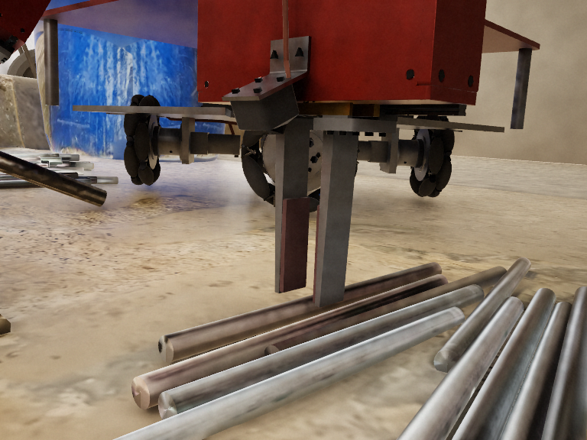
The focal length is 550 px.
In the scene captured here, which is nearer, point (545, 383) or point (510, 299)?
point (545, 383)

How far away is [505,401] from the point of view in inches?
7.72

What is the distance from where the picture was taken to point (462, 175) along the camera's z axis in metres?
1.664

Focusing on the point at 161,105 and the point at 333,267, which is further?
the point at 161,105

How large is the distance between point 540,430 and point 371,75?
156 millimetres

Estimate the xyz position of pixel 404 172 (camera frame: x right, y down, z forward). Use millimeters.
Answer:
(338, -145, 1672)

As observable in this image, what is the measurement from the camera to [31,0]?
59.8 cm

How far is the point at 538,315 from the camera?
0.293 metres

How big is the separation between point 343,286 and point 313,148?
0.358 meters

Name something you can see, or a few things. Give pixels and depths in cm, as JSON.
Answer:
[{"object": "metal rod", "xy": [459, 375], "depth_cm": 21.7}]

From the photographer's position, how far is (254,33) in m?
0.297

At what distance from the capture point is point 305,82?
274mm

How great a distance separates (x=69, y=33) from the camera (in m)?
1.406

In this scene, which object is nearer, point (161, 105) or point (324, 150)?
point (324, 150)

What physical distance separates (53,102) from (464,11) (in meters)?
0.759

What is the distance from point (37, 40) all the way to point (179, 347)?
1519mm

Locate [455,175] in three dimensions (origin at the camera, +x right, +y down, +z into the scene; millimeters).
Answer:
(486, -134, 1648)

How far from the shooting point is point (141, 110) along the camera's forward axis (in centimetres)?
66.4
